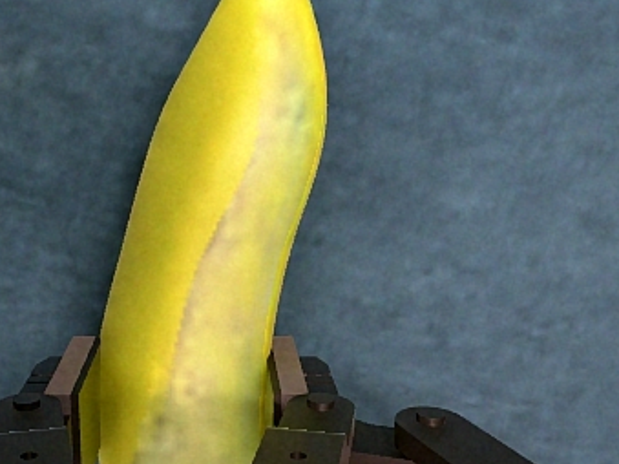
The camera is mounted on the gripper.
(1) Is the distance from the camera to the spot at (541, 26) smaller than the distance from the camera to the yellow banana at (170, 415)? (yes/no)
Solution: No.
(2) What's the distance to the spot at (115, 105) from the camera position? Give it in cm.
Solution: 20.4 cm.
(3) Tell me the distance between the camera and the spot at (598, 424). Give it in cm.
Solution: 23.2 cm.
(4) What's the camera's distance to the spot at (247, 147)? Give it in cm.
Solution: 16.2 cm.
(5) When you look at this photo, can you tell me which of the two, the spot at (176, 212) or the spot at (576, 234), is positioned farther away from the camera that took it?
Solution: The spot at (576, 234).
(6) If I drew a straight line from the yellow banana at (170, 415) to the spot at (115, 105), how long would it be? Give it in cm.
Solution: 7.5 cm.
